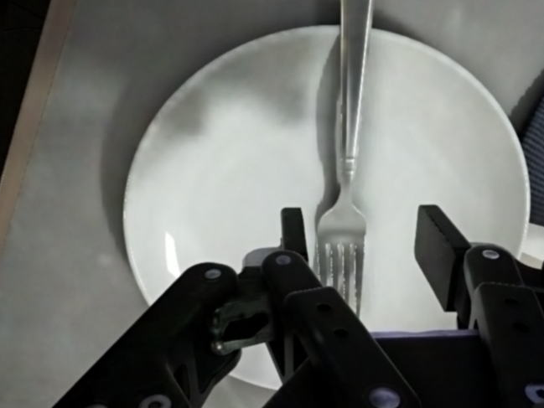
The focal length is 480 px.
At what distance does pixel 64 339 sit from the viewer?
0.288 m

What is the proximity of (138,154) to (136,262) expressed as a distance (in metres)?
0.056

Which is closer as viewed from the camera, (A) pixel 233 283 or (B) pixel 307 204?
(A) pixel 233 283

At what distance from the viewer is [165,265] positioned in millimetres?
247

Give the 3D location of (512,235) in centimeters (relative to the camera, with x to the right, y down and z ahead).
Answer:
(12.1, 1.6, 23.3)

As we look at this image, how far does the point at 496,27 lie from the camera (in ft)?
0.717

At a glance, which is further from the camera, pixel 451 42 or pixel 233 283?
pixel 451 42

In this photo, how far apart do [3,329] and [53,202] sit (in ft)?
0.298

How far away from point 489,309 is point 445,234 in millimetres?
50

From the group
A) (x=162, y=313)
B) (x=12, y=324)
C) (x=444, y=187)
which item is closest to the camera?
(x=162, y=313)

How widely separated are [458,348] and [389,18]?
16.9 cm

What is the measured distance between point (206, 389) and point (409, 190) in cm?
16.0

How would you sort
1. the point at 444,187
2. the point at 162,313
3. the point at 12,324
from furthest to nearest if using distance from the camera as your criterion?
the point at 12,324 > the point at 444,187 > the point at 162,313

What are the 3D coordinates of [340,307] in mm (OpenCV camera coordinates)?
(14, 22, 99)

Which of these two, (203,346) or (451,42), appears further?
(451,42)

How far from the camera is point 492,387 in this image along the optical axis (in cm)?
8.3

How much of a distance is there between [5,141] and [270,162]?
970mm

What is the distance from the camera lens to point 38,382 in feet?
0.986

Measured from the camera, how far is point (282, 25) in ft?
0.720

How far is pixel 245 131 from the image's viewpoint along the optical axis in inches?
8.95

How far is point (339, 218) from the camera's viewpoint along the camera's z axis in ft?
0.791

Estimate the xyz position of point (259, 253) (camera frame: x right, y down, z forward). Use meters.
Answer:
(-0.004, 0.015, 0.143)

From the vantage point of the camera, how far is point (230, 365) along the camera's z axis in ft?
0.411
